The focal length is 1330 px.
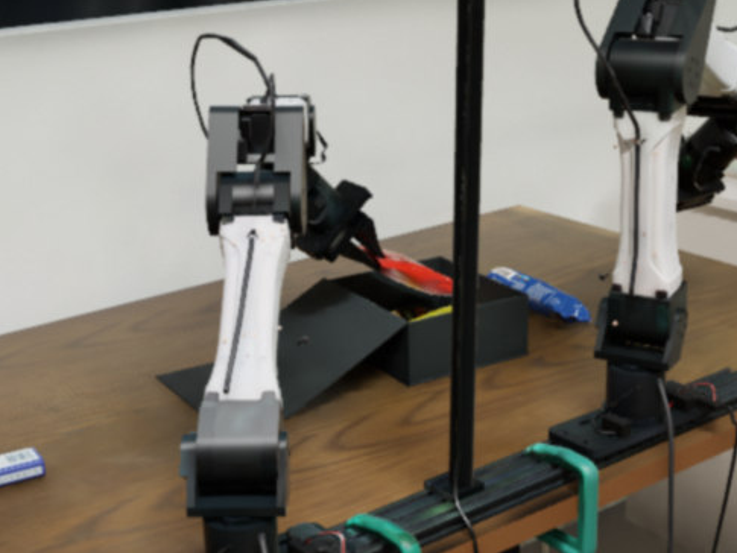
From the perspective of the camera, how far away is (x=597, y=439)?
4.482 feet

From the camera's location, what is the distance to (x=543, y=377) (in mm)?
1602

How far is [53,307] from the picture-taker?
190.0cm

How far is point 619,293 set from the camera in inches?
54.46

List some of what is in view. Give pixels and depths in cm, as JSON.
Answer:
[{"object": "mint box", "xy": [17, 465], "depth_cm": 136.2}]

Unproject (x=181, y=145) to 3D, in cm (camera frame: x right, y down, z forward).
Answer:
(-27.7, -19.4, 196.5)

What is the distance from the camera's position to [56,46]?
1.81 m

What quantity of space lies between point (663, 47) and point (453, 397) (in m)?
0.40

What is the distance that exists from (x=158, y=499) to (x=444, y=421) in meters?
0.34

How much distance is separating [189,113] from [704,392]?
2.864 feet

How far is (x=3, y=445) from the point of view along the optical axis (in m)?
1.46

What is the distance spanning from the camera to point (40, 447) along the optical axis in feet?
4.76

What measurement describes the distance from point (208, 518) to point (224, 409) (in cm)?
9.1

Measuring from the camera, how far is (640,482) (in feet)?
4.51

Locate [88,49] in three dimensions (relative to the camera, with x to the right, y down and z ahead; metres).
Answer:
(-0.387, -0.314, 1.839)

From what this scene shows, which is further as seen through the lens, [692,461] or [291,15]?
[291,15]

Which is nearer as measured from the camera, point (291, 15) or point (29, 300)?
point (29, 300)

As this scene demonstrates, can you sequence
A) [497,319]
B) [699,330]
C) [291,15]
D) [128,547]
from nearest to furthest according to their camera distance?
[128,547], [497,319], [699,330], [291,15]
